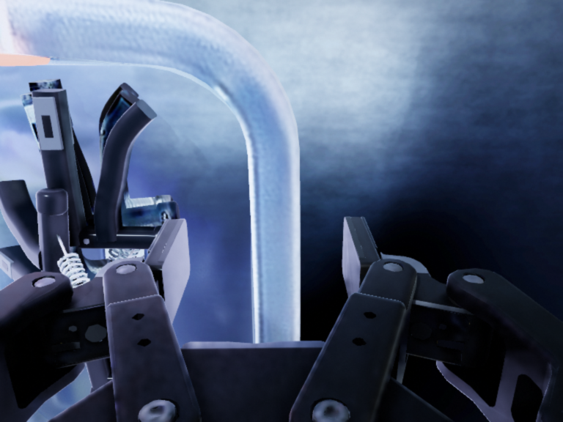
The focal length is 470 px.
What's the depth to the spot at pixel 171,5? (in centimetres) Number only.
13.8
What's the depth to the spot at pixel 357,240? (in centimetres) Number only.
14.1
What's the depth to the spot at pixel 50,315? (in centimetres) Number only.
11.2
What's the depth to the spot at pixel 185,263? (in centimetres) Number only.
16.0
What's the depth to the spot at pixel 78,230? (in centimetres) Number only.
32.2
What's the depth to the spot at pixel 57,223? (in centimetres) Number only.
29.5
How far back from the lens is the spot at pixel 117,384? (in centimetres) Number only.
7.5
Tell me how far it is between the spot at pixel 117,384 and the spot at pixel 357,240. (in centimetres) Number only.
8.4
